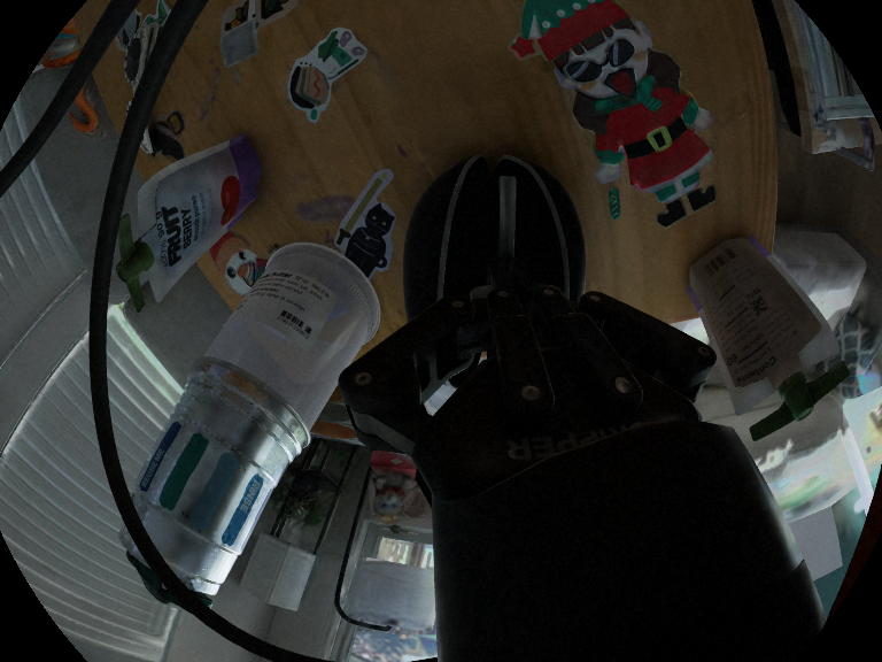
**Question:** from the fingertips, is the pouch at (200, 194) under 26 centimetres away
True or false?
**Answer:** True.

